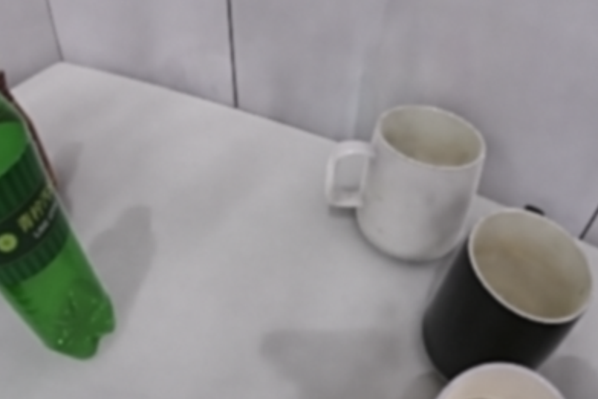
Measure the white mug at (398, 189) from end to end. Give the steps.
Real size ~ 12.0 cm
Edge pixels: (381, 250), (422, 105)
Size in pixels = sqrt((422 - 381)**2 + (250 - 105)**2) = 151 px
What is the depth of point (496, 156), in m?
0.339
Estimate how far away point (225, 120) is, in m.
0.461
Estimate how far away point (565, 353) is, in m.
0.254
